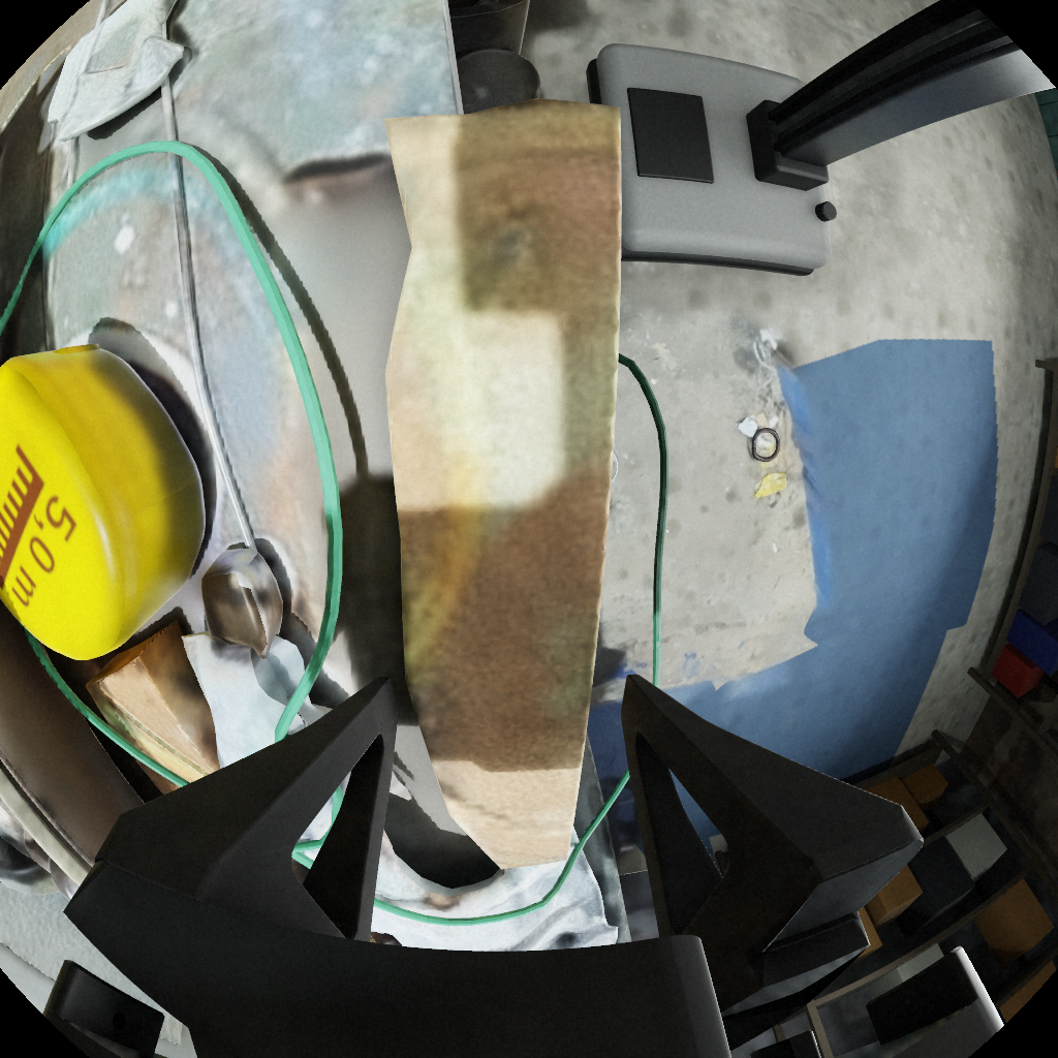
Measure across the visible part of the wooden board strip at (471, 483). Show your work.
Physical span ≈ 4.1 cm
Edge pixels: (394, 484), (611, 482)
Span in pixels = √((611 − 394)² + (484 − 482)²) = 217 px
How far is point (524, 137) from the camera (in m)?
0.064
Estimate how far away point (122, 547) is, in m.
0.069
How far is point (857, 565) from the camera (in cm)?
120.7
